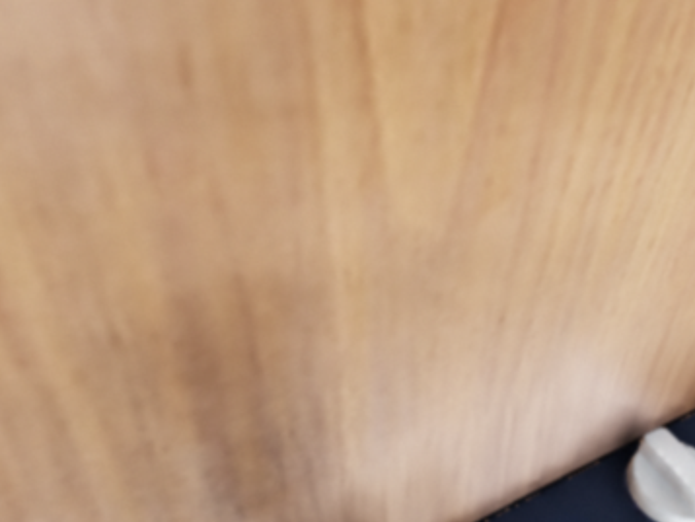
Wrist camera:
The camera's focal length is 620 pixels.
I'd like the distance from the camera to point (483, 337). 127mm
For this image, is the camera closer to point (281, 36) or not, when compared with point (520, 184)? Reply YES or NO. YES
Estimate depth: point (516, 65). 92mm
I want to know how far point (115, 234) is from the camera. 83mm
Point (666, 519) closer than 70mm to the lens? Reply YES or NO. NO
Would point (322, 429) be more than 49mm from the camera in this shot? Reply YES or NO. YES
What's the distance between point (115, 234) and point (666, 519)? 158mm
Compute the norm of the vector from point (516, 65) to point (483, 337). 58mm
